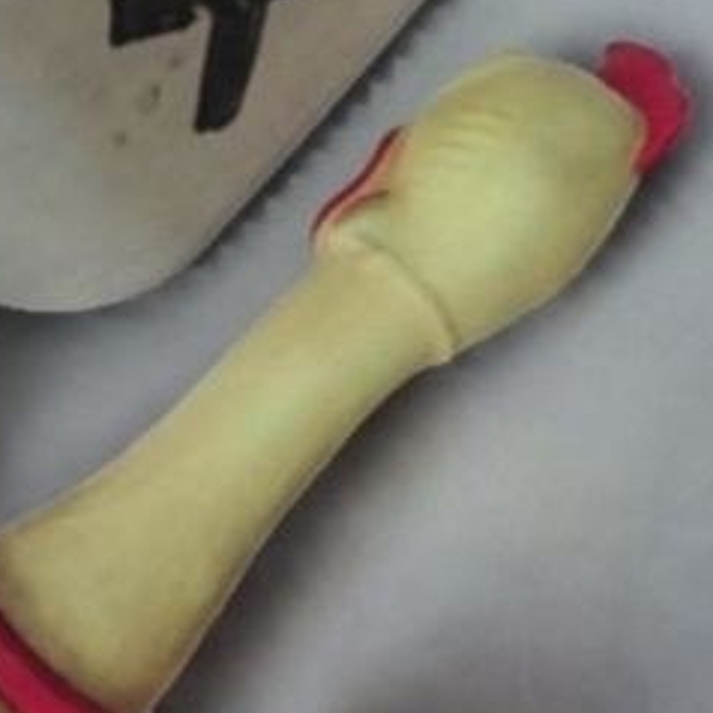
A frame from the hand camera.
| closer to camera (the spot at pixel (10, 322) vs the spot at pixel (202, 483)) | The spot at pixel (202, 483) |
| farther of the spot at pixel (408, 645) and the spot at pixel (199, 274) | The spot at pixel (199, 274) |
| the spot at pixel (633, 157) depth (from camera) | 23.2 cm |
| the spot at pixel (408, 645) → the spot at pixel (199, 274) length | 9.3 cm |
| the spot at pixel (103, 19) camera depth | 21.0 cm |
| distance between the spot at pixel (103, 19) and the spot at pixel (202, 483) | 7.3 cm |
